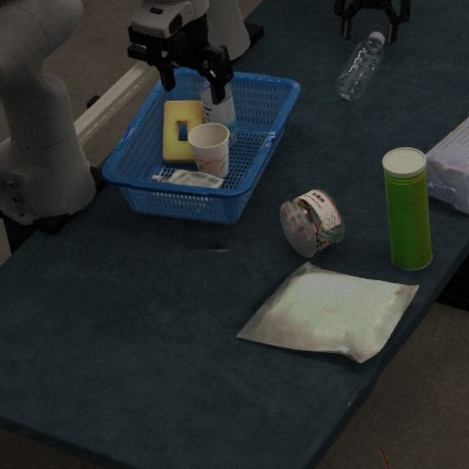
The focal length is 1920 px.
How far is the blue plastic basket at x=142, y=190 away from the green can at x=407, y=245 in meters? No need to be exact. 0.5
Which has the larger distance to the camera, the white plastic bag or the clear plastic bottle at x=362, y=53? clear plastic bottle
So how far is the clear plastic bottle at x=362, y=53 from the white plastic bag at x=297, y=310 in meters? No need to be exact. 0.7
